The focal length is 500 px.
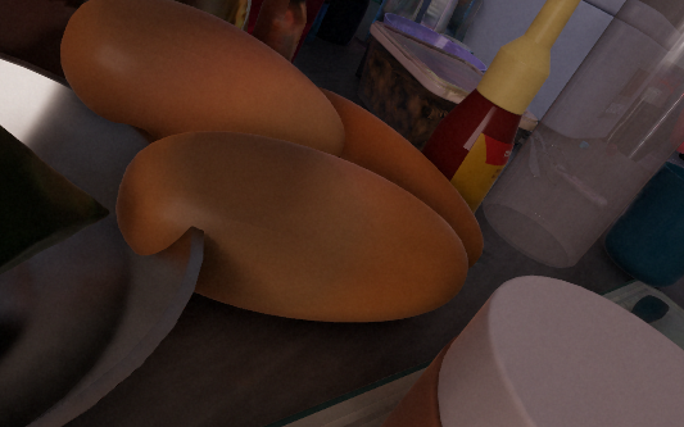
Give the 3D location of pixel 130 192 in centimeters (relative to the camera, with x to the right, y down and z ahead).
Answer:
(-7.4, -0.7, 17.7)

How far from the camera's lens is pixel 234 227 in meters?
0.175

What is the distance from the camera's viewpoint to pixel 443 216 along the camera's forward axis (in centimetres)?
27.4

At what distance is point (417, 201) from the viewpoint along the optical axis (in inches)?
8.87

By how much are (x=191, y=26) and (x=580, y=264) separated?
0.373 metres

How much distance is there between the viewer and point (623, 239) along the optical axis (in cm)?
45.2

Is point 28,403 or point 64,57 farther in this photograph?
point 64,57

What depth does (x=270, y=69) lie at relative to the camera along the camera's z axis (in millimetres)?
225

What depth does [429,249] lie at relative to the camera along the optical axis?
0.214 meters

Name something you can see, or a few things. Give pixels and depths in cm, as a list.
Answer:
- dark teal mug (676, 217): 41.6 cm
- tall jug (675, 76): 31.5 cm
- red bottle (479, 155): 30.9 cm
- food box lid (458, 72): 49.4 cm
- orange-brown oval food (261, 195): 17.8 cm

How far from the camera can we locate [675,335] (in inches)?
12.69

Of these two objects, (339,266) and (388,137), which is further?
(388,137)

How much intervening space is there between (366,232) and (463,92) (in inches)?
10.51

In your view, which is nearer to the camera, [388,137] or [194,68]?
[194,68]

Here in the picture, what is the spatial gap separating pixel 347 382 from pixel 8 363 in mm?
123

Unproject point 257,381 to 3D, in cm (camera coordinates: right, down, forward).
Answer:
(-3.3, 6.6, 19.4)

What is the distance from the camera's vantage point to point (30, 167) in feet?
0.467

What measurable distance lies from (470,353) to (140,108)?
162 millimetres
